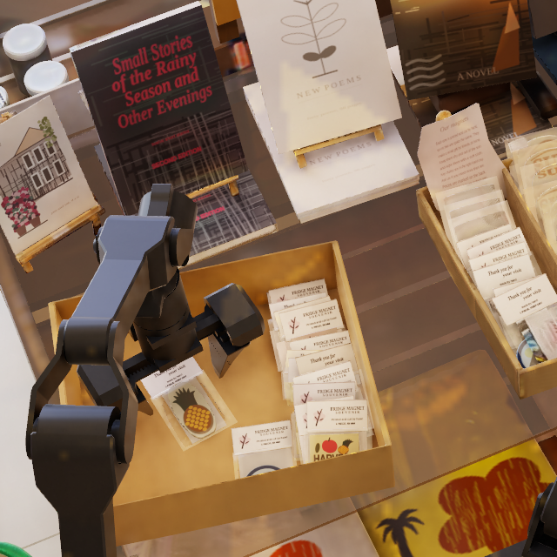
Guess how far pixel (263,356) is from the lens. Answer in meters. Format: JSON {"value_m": 1.91}
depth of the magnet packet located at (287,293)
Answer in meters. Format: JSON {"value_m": 1.93}
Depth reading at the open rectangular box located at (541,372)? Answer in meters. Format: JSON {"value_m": 1.81}
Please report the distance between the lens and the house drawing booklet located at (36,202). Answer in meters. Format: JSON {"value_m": 1.98}
